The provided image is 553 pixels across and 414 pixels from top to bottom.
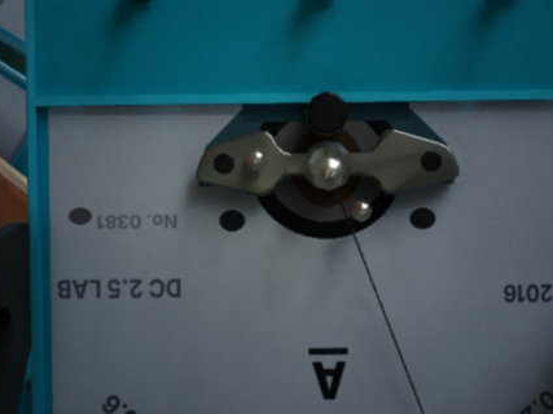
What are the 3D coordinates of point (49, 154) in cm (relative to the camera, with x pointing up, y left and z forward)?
(0.8, 3.6, 12.6)

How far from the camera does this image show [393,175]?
0.401 ft

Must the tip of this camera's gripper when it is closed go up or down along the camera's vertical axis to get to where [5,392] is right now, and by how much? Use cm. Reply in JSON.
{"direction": "down", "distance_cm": 1.9}

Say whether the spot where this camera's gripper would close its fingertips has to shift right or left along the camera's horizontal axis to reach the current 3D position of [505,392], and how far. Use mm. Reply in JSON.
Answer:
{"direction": "right", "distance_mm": 28}

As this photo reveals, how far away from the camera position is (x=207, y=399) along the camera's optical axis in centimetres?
12.6

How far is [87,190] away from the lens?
12.6 cm

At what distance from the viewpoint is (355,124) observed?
0.125 meters

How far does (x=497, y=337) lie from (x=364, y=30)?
5.3cm

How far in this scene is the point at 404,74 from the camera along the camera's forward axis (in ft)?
0.411

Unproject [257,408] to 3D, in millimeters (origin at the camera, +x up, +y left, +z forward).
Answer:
(-32, 3, 126)

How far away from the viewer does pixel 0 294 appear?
11.2 centimetres

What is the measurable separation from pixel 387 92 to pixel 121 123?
42 mm

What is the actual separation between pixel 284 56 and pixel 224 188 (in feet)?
0.075

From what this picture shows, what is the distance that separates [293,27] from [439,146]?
0.097 feet

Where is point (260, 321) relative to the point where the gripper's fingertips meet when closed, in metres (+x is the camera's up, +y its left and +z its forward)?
(-0.010, 0.011, -0.003)

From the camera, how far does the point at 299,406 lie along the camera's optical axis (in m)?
0.126

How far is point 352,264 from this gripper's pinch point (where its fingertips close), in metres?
0.005

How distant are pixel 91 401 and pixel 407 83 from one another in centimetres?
7.1

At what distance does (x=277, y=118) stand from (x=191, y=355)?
1.58 inches

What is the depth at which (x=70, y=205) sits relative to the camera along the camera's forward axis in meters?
0.126

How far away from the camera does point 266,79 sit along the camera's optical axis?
0.412 feet

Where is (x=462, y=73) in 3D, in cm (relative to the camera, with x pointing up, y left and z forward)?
(2.1, -2.9, 12.5)
